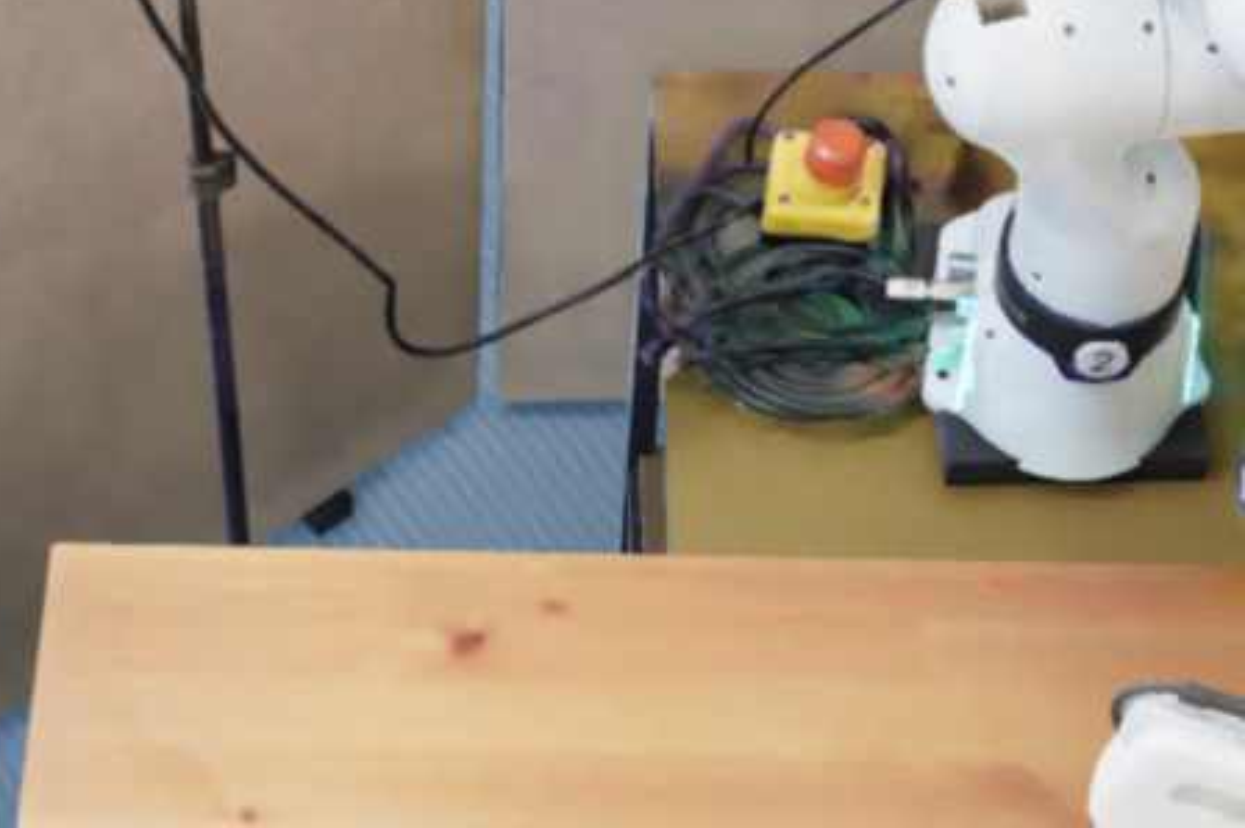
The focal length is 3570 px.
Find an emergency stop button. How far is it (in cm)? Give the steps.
Location: (801, 207)
Edge pixels: (816, 244), (830, 120)
Apparent span = sqrt((830 - 816)^2 + (244 - 120)^2) = 125 px
True span ≈ 8.8 cm
Depth = focal length * true span / apparent span = 3570 * 8.8 / 125 = 251.3 cm
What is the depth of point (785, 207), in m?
2.389
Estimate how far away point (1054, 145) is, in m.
2.061
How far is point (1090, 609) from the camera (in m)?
2.055
